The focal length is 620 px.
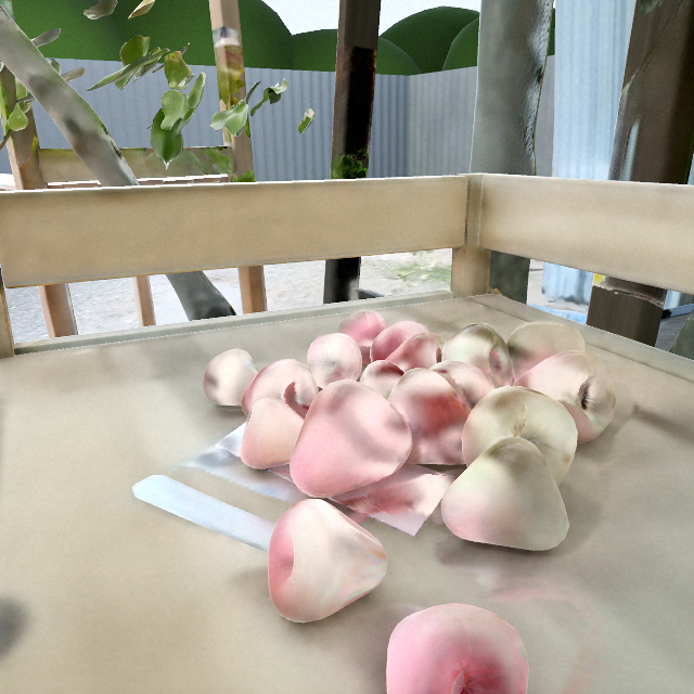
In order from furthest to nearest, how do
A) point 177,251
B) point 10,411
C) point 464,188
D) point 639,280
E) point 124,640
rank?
point 464,188, point 177,251, point 639,280, point 10,411, point 124,640

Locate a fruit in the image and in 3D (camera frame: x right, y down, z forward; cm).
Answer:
[269,416], at (-3.1, 2.8, 24.6)

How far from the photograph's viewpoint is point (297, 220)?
0.454 meters

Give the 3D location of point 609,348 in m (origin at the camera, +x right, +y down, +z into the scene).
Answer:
(0.168, 0.001, 0.398)

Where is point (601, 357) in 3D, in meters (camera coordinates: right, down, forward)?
(0.158, 0.006, 0.388)

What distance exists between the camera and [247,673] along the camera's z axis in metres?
0.159

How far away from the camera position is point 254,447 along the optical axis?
0.244 metres

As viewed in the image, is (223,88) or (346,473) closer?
(346,473)

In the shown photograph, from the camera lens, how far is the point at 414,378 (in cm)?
24.7

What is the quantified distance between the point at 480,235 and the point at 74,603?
41.8cm

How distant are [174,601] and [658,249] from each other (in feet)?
1.062

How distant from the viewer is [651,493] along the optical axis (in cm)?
23.8

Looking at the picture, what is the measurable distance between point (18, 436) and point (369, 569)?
0.651ft

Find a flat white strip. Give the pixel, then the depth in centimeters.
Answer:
(164, 496), 23.4 centimeters

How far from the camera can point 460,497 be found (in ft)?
0.657

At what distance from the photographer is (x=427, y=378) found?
0.247 m

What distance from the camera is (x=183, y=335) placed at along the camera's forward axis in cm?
44.1

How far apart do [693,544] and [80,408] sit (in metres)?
0.279
